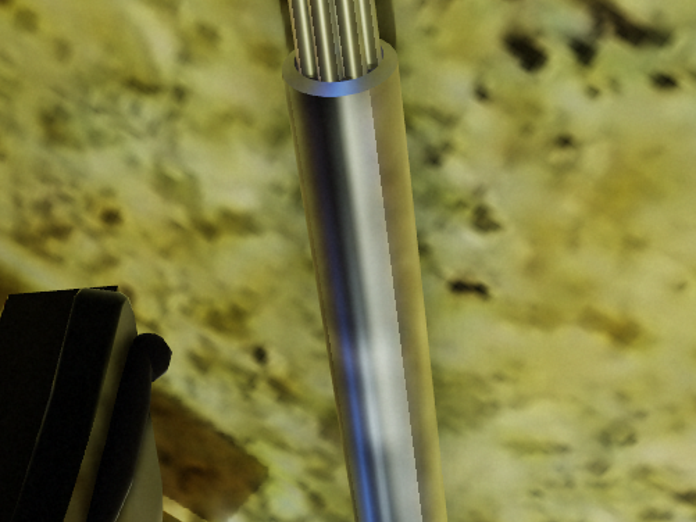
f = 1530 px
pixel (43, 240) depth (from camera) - 29.1 cm
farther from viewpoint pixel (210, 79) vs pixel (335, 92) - Pixel (210, 79)
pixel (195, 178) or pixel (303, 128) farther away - Pixel (195, 178)
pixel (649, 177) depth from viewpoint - 23.7 cm
